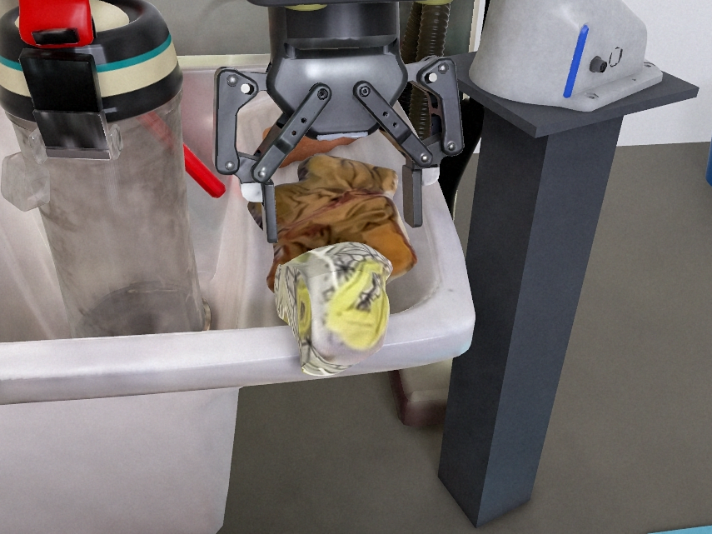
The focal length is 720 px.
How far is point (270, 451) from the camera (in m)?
1.300
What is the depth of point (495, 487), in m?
1.145
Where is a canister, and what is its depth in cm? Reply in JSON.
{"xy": [94, 168], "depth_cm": 62.9}
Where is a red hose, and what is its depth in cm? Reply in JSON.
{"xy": [215, 184], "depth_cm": 84.1}
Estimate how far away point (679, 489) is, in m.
1.261
